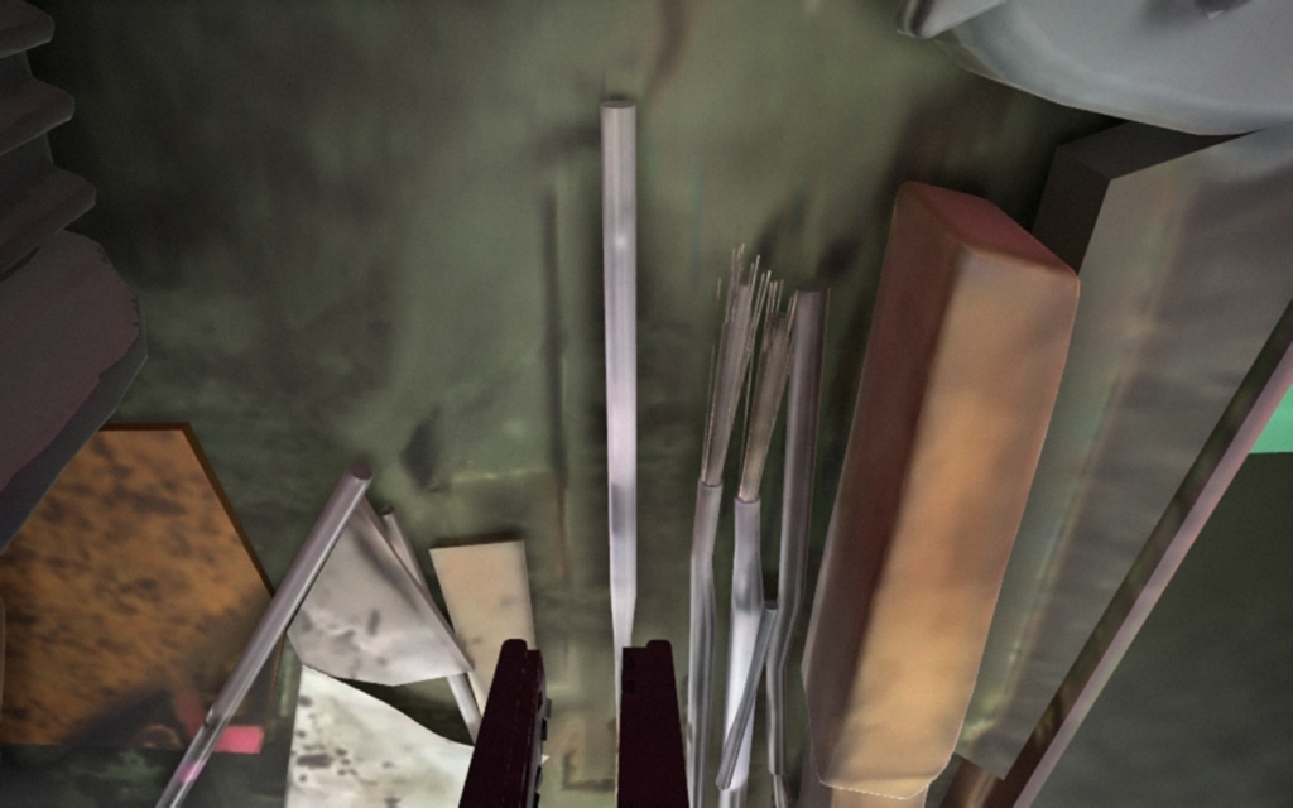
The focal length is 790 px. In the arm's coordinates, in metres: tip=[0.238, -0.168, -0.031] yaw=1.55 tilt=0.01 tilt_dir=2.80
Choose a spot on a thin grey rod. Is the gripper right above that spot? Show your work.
Thin grey rod: pixel (614, 145)
Going straight down, the gripper lands at: (599, 530)
Offset right in the image ≈ 0.004 m
Offset up in the image ≈ 0.073 m
Image right, in the arm's axes = (cos(yaw), sin(yaw)) = (cos(1.55), sin(1.55)) = (0.021, 1.000)
Image up, in the arm's axes = (-sin(yaw), cos(yaw)) = (-1.000, 0.021)
Move = offset right × image right + offset up × image up = 0.004 × (0.021, 1.000) + 0.073 × (-1.000, 0.021) = (-0.073, 0.006) m
Target = tip + move = (0.238, -0.168) + (-0.073, 0.006) = (0.165, -0.162) m
Distance to move = √((-0.073)² + 0.006²) = 0.073 m
Lined up (within 0.02 m)? 0.073 ≥ 0.02, so no
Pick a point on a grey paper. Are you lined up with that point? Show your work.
Grey paper: pixel (373, 585)
Going straight down, the gripper lands at: (599, 530)
Offset right in the image ≈ -0.044 m
Offset up in the image ≈ -0.011 m
Image right, in the arm's axes = (cos(yaw), sin(yaw)) = (cos(1.55), sin(1.55)) = (0.021, 1.000)
Image up, in the arm's axes = (-sin(yaw), cos(yaw)) = (-1.000, 0.021)
Move = offset right × image right + offset up × image up = -0.044 × (0.021, 1.000) + (-0.011) × (-1.000, 0.021) = (0.010, -0.044) m
Target = tip + move = (0.238, -0.168) + (0.010, -0.044) = (0.248, -0.212) m
Distance to move = √(0.010² + (-0.044)²) = 0.045 m
Lined up (within 0.02 m)? 0.045 ≥ 0.02, so no
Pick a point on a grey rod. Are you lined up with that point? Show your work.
Grey rod: pixel (315, 549)
Going straight down, the gripper lands at: (599, 530)
Offset right in the image ≈ -0.052 m
Offset up in the image ≈ 0.001 m
Image right, in the arm's axes = (cos(yaw), sin(yaw)) = (cos(1.55), sin(1.55)) = (0.021, 1.000)
Image up, in the arm's axes = (-sin(yaw), cos(yaw)) = (-1.000, 0.021)
Move = offset right × image right + offset up × image up = -0.052 × (0.021, 1.000) + 0.001 × (-1.000, 0.021) = (-0.002, -0.052) m
Target = tip + move = (0.238, -0.168) + (-0.002, -0.052) = (0.236, -0.220) m
Distance to move = √((-0.002)² + (-0.052)²) = 0.052 m
Lined up (within 0.02 m)? 0.052 ≥ 0.02, so no
